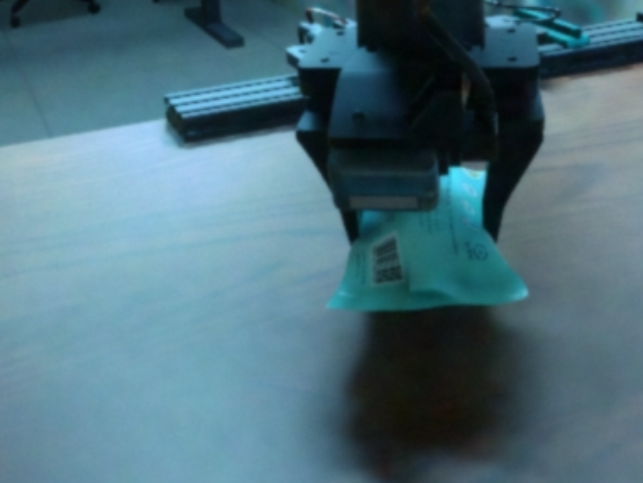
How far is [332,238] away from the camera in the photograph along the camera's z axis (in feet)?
1.892

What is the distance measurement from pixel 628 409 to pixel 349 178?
5.81 inches

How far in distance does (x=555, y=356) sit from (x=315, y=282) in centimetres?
13.1

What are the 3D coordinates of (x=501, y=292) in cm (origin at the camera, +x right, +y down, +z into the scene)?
(7.6, 2.1, 44.0)

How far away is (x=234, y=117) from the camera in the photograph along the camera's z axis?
74.2cm

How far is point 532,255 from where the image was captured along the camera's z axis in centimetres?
54.6

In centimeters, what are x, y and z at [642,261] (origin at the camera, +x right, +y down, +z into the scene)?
(16.3, 1.0, 53.3)

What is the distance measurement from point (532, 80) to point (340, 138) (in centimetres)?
9.2

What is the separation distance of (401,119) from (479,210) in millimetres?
114

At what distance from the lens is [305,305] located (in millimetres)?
509

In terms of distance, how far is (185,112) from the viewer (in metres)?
0.734

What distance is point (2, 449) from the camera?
0.415 metres

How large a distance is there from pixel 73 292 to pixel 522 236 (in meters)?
0.243

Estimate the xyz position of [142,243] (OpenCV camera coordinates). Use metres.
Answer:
(-0.102, 0.001, 0.583)

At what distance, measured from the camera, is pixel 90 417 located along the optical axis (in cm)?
43.2

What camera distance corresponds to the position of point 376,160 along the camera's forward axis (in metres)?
0.381

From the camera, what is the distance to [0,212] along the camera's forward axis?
634 millimetres
